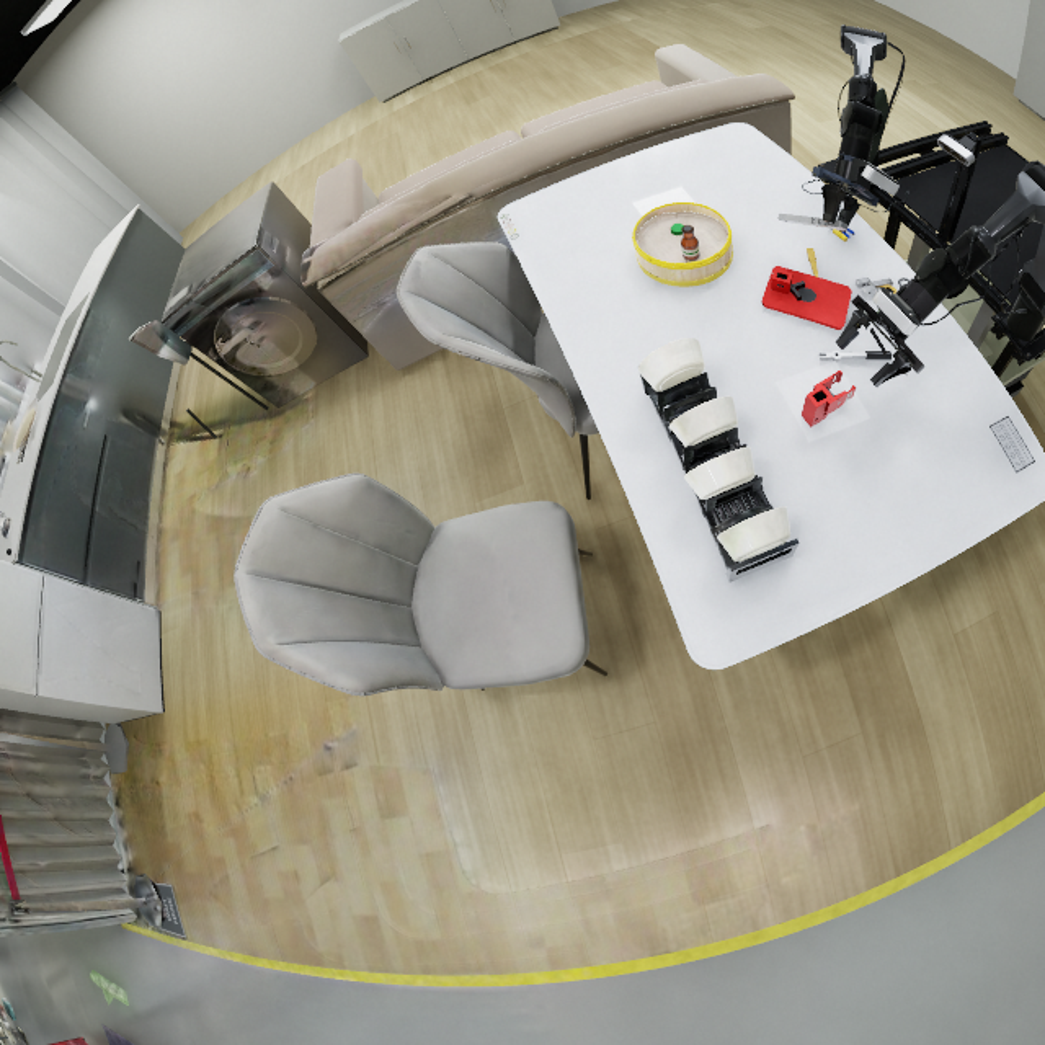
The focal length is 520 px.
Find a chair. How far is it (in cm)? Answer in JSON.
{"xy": [369, 577], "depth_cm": 116.4}
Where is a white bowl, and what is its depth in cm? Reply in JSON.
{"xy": [760, 541], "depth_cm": 67.4}
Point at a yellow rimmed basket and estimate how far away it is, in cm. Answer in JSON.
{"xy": [720, 258], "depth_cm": 90.8}
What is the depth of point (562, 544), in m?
1.190
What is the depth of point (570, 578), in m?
1.161
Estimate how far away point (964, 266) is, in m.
0.518
